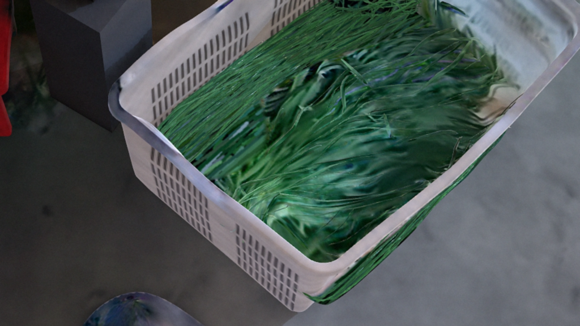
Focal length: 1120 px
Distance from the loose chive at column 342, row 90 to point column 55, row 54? Around 0.50 metres
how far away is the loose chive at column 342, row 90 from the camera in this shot Around 1.96 metres
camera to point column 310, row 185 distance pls Around 1.86 metres
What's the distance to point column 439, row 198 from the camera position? Around 1.89 metres
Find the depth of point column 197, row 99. Around 1.92 metres
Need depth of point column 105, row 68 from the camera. Around 1.88 metres
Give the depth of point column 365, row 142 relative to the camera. Around 1.93 metres
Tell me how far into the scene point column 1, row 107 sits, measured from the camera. Around 1.99 metres
